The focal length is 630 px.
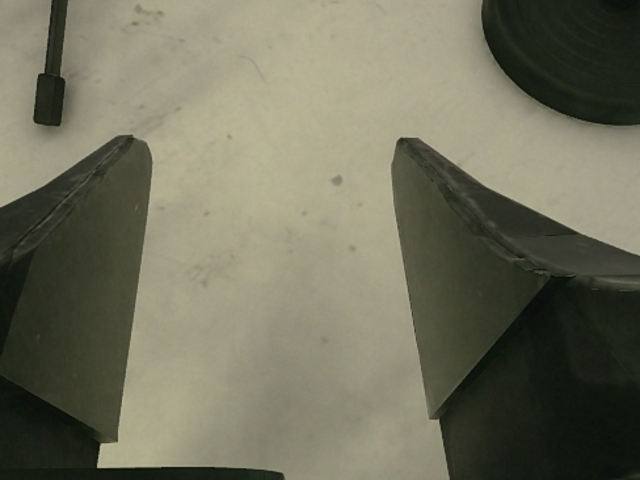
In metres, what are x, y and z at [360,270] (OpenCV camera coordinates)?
(0.016, 0.013, 0.258)

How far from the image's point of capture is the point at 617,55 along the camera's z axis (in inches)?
10.91

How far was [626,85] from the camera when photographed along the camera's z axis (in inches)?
10.76

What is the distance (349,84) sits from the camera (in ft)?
0.953

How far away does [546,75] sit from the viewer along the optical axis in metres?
0.276

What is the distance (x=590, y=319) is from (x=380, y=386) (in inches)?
7.14

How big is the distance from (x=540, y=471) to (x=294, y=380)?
0.544 ft

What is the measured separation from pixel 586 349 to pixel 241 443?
18.6cm

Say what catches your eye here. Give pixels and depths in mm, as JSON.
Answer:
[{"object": "black microphone stand", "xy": [53, 83], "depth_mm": 267}]

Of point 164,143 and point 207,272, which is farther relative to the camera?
point 164,143

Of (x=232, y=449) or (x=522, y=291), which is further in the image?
(x=232, y=449)

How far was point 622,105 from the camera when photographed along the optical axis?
10.71 inches

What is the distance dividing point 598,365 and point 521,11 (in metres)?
0.256

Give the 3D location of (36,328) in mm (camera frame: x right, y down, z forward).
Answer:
(-39, 12, 85)

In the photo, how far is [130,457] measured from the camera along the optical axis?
0.230 metres

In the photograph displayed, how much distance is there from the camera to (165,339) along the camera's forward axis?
0.246 metres

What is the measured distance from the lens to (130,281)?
133mm

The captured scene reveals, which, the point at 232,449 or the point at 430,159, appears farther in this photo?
the point at 232,449
